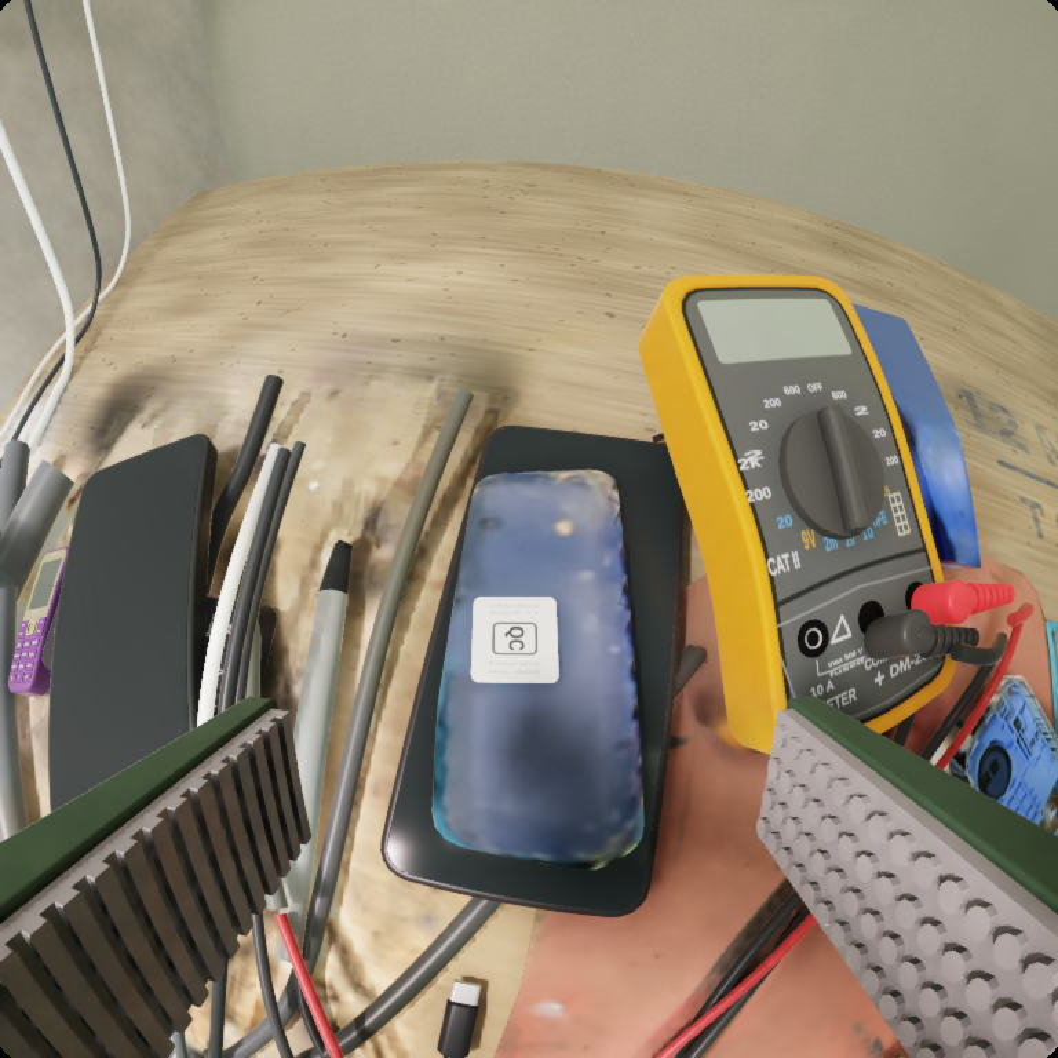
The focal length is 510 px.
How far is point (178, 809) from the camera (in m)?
0.04
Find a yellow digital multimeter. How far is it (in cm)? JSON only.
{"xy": [740, 374], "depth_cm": 13.1}
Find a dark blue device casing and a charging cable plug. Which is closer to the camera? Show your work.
Dark blue device casing: pixel (550, 785), depth ≈ 12.2 cm
Charging cable plug: pixel (464, 995), depth ≈ 10.2 cm
Depths: 10.2 < 12.2
Closer to the camera: charging cable plug
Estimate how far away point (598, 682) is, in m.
0.14
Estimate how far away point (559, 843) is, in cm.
11.4
